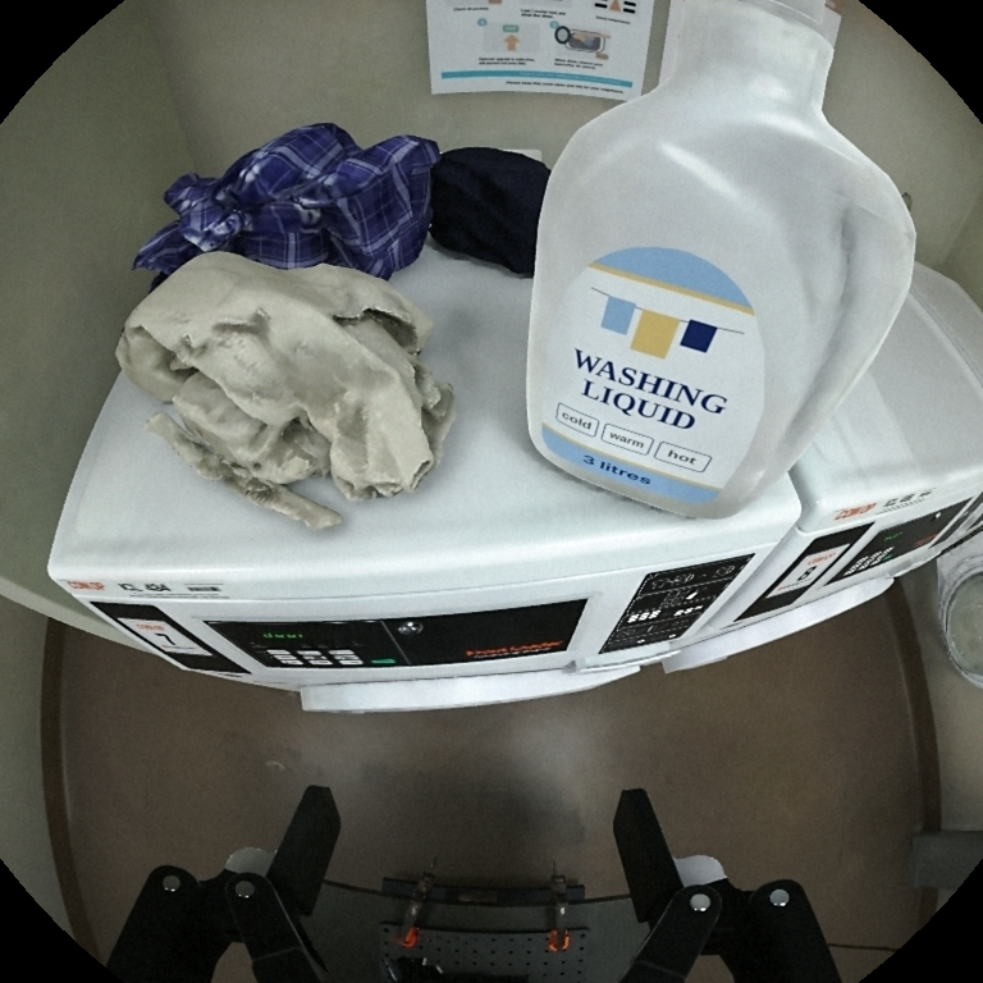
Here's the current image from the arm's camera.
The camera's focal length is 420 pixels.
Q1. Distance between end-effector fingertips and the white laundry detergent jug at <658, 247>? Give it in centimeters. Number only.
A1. 19.2

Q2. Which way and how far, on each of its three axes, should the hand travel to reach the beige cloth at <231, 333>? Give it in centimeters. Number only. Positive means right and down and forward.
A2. [-15.6, -17.2, 13.2]

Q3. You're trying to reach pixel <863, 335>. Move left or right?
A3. right

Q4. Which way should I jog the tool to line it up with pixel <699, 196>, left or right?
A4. right

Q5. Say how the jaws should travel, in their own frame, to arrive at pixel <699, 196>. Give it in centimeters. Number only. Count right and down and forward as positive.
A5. [7.4, -18.9, 2.4]

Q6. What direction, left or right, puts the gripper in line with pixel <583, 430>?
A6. right

